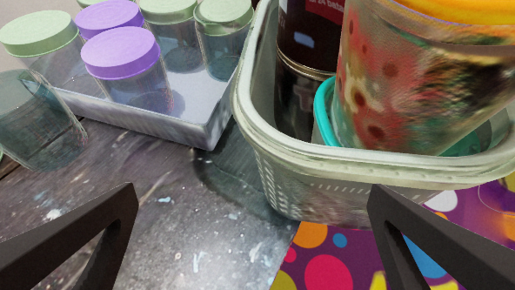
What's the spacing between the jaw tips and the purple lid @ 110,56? Around 11.8 inches, I'd say.
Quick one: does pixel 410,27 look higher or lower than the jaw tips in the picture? Pixel 410,27 is higher in the picture.
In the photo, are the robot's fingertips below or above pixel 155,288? The robot's fingertips appear above pixel 155,288 in the photo.
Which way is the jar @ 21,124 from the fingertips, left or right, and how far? Estimate: 10.4 inches left.
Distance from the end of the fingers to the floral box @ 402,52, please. roughly 3.9 inches
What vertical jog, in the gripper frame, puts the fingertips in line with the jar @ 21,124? The gripper's vertical error to the jar @ 21,124, expressed in its own frame, is 2.4 inches down.
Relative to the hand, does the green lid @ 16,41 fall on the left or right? Left, as far as I can tell.
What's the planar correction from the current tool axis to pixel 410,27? The offset is 2.7 inches right and 2.4 inches up.
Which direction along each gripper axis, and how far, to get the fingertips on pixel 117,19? In the gripper frame, the offset from the fingertips to pixel 117,19 is 7.9 inches left, 1.2 inches up and 12.8 inches forward.
